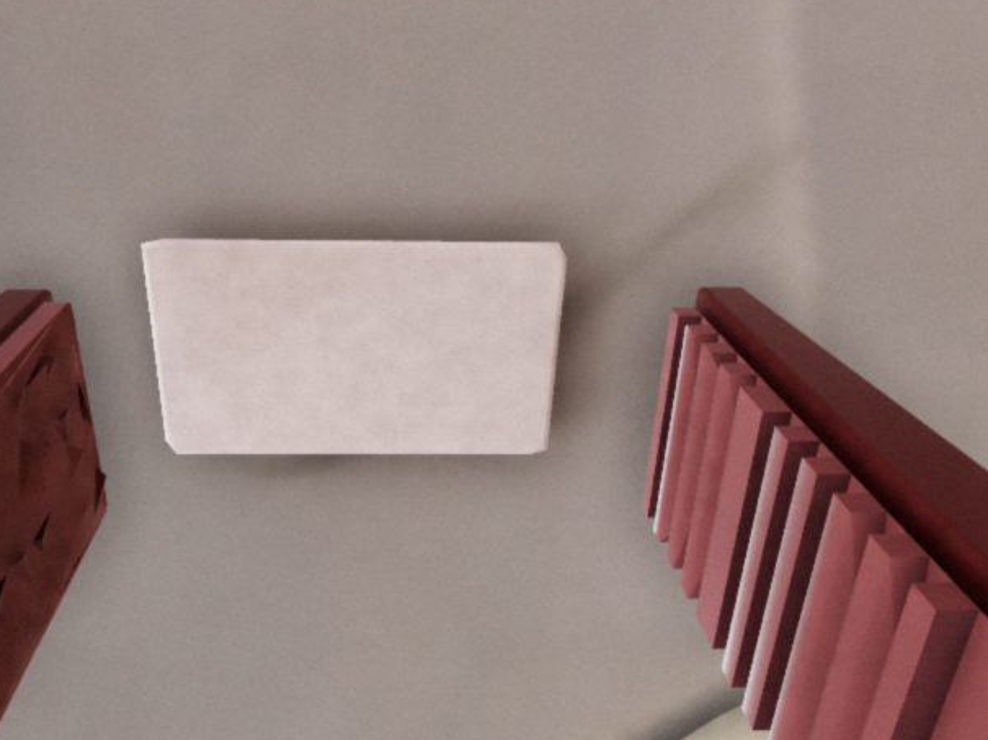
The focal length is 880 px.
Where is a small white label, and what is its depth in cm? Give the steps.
Pixel: (304, 311)
Opposite edges: (153, 346), (558, 346)
Size in pixels = 558 - 153 = 405 px
True size ≈ 4.2 cm
Depth = focal length × true size / size in pixels = 880 × 4.2 / 405 = 9.1 cm
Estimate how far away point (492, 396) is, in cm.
9.4
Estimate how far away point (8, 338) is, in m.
0.066
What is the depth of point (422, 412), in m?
0.095
